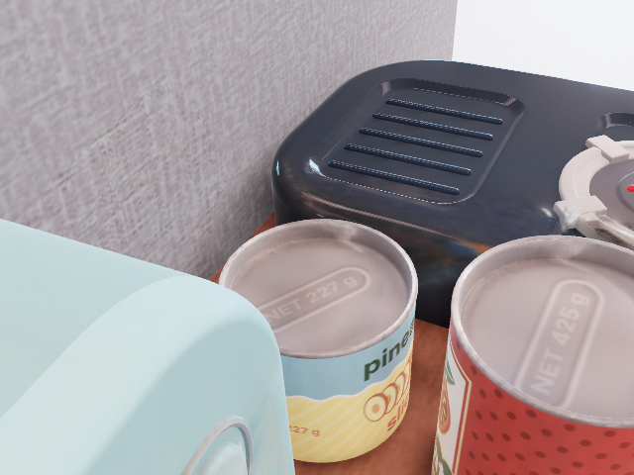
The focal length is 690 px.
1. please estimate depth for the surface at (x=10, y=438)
The camera is 67 mm from the surface at (x=10, y=438).
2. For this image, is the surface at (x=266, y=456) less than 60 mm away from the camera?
no
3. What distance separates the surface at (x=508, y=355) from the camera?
The camera is 174 mm from the surface at (x=508, y=355).
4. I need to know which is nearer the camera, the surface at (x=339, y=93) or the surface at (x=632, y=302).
It's the surface at (x=632, y=302).
